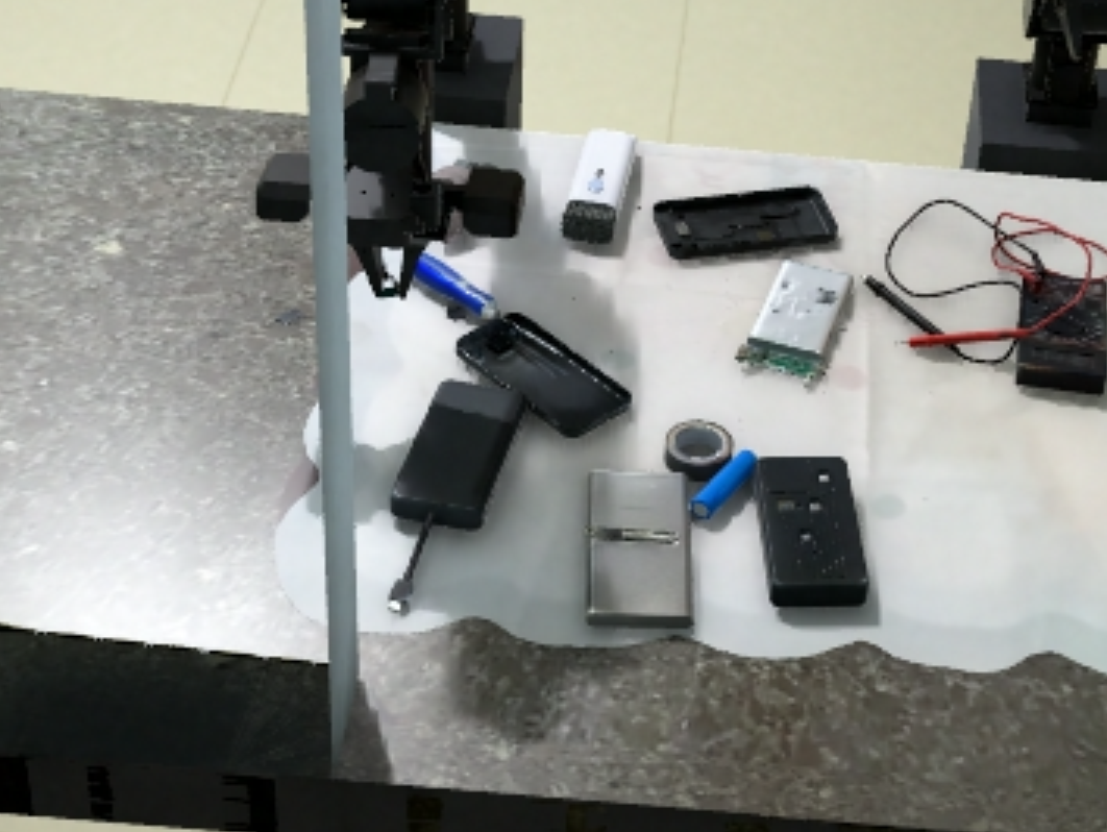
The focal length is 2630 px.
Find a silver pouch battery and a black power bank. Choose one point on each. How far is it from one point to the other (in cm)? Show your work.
Silver pouch battery: pixel (795, 326), depth ≈ 206.6 cm
Black power bank: pixel (458, 430), depth ≈ 192.1 cm
Offset in the image plane ≈ 25.9 cm
Depth offset = 206.6 - 192.1 = 14.5 cm
Distance = sqrt(offset in the image plane^2 + depth offset^2) = sqrt(25.9^2 + 14.5^2) = 29.7 cm
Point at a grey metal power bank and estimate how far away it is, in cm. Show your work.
Pixel: (626, 592)
Edges: (587, 548), (691, 548)
Apparent size = 691 - 587 = 104 px
Physical size ≈ 7.3 cm
Distance = focal length * physical size / apparent size = 2630 * 7.3 / 104 = 184.6 cm
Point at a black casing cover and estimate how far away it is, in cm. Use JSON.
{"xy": [589, 389], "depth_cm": 200.0}
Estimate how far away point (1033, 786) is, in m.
1.72
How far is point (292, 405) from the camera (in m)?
1.96
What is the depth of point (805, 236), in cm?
216.1
